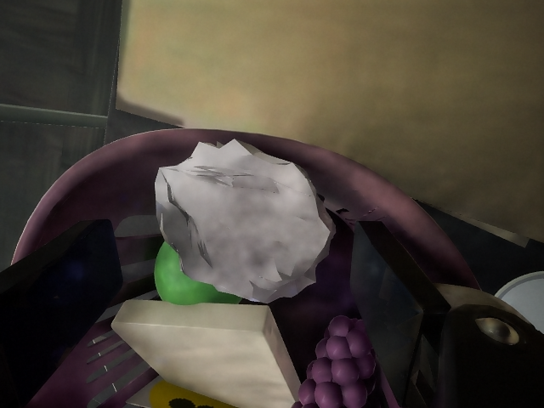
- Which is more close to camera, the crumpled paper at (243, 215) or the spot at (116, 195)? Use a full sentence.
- Of the crumpled paper at (243, 215) and the spot at (116, 195), the shallower in depth is the crumpled paper at (243, 215).
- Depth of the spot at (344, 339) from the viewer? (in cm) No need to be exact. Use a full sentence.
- The spot at (344, 339) has a depth from the camera of 14 cm.
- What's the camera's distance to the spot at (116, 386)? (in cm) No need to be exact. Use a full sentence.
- From where the picture was taken, the spot at (116, 386) is about 16 cm away.
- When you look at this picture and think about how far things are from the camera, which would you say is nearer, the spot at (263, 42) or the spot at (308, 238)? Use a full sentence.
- Between the spot at (308, 238) and the spot at (263, 42), the nearer to the camera turns out to be the spot at (308, 238).
